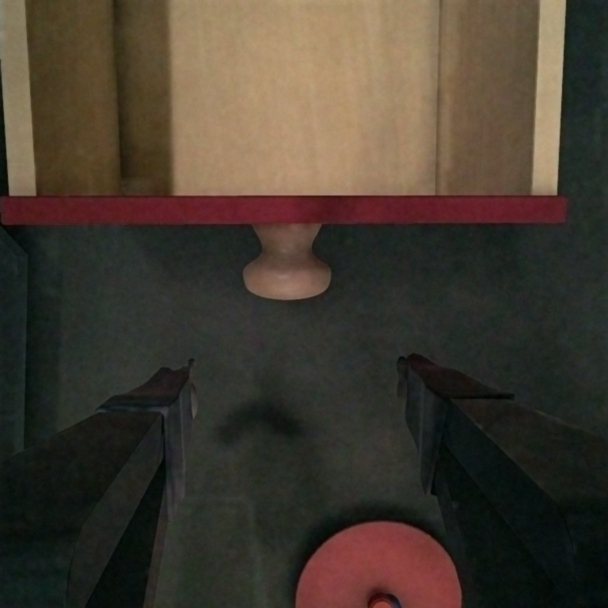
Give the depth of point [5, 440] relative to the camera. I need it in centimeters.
21.1 cm.
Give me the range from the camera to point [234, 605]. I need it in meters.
0.253 m.
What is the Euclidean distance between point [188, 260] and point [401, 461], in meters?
0.106 m.
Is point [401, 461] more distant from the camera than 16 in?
No.
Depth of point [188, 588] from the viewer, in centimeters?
25.1 cm.
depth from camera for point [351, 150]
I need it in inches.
8.6 in.
